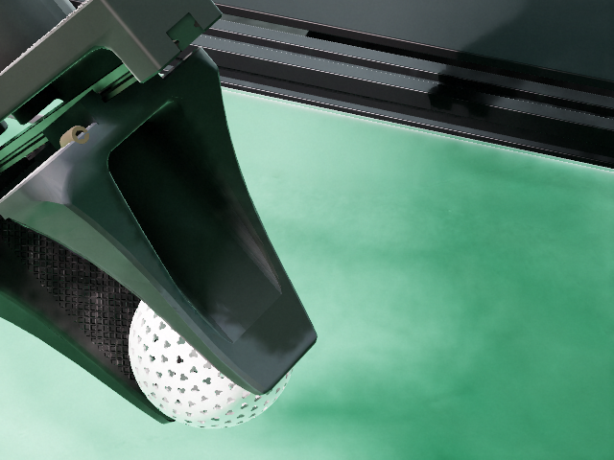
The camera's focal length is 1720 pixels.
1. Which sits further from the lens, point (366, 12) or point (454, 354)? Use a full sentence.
Looking at point (454, 354) and point (366, 12), the one further back is point (366, 12).
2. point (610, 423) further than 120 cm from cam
No
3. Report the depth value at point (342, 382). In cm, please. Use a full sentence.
Along the camera's viewing axis, point (342, 382) is 62.3 cm out.
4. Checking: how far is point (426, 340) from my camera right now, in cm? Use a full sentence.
Measured from the camera, point (426, 340) is 64.3 cm away.
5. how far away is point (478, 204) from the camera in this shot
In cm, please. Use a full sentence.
By my estimate, point (478, 204) is 71.1 cm from the camera.
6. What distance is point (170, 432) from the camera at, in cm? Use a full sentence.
Seen from the camera, point (170, 432) lies at a depth of 60.3 cm.
